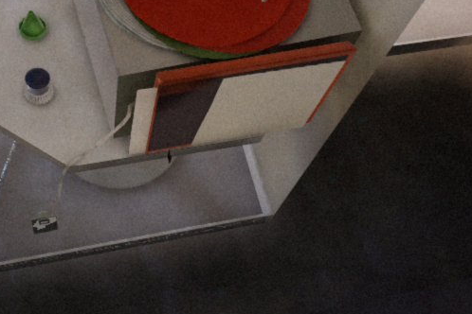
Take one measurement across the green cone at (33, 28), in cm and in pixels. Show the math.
True size ≈ 6.6 cm
Edges: (22, 19), (43, 36)
Size in pixels = √((43 - 22)² + (36 - 19)²) = 27 px
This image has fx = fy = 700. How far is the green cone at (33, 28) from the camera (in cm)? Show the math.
Depth = focal length × true size / size in pixels = 700 × 6.6 / 27 = 171.1 cm
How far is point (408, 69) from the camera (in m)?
2.772
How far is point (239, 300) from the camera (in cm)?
230.8
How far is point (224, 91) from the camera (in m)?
1.475
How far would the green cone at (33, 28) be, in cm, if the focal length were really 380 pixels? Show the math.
Depth = focal length × true size / size in pixels = 380 × 6.6 / 27 = 92.9 cm
